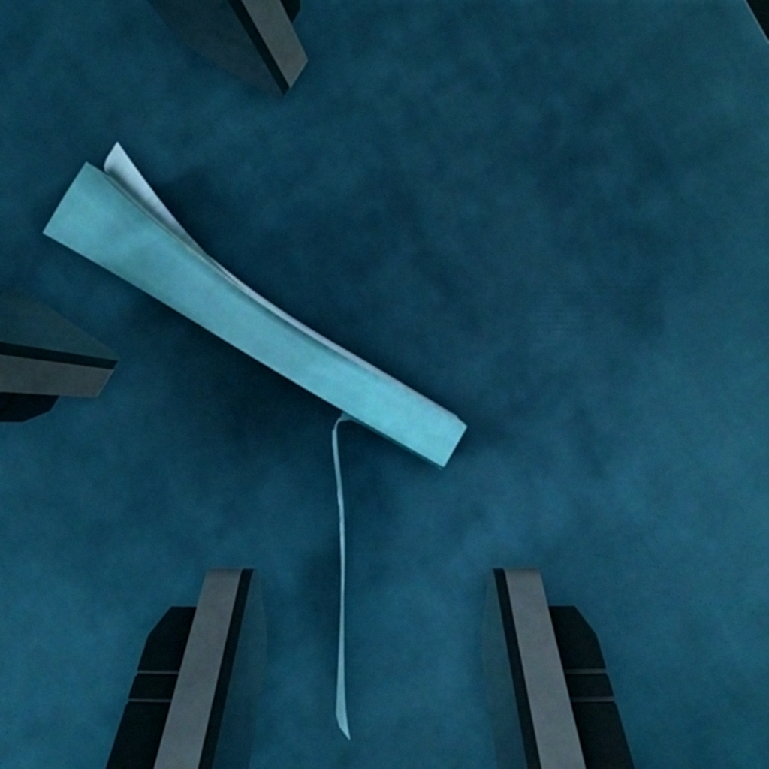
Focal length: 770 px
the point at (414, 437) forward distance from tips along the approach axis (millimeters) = 25
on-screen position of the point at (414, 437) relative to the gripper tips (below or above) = above
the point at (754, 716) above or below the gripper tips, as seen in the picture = below
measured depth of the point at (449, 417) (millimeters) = 125
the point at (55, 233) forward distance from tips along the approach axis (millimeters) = 43
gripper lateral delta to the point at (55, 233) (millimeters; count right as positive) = -51
